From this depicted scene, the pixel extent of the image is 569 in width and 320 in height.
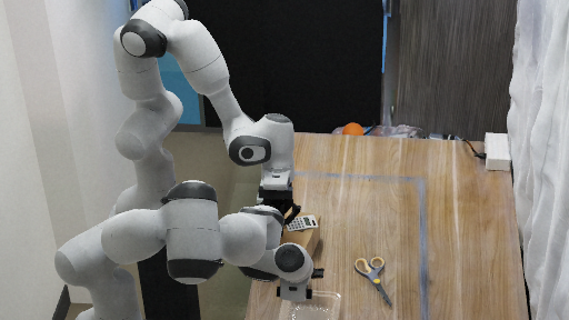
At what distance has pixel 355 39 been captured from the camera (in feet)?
14.575

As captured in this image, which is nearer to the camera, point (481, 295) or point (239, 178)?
point (481, 295)

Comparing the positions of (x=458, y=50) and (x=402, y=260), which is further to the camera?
(x=458, y=50)

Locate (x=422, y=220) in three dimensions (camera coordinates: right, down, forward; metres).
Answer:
(0.405, 0.177, 2.986)

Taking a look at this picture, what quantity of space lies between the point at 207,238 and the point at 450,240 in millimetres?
1011

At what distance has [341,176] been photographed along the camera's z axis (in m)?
3.165

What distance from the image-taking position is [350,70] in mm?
4540

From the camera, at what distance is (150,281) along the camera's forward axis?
120.69 inches

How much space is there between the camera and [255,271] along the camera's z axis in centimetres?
248.8

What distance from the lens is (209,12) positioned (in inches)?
174.13

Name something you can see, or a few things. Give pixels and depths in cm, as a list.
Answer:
- white rectangular block (501, 157): 314.3 cm
- scissors (373, 270): 280.4 cm
- calculator (298, 221): 285.2 cm

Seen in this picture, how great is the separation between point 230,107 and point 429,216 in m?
0.704

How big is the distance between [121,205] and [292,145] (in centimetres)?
57.7

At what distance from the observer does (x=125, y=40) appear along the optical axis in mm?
2516

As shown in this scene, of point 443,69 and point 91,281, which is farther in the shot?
point 443,69

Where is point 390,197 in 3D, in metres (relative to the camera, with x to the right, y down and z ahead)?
(0.320, 0.112, 3.076)

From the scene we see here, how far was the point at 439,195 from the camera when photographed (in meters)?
3.078

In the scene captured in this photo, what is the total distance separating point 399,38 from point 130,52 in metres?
2.112
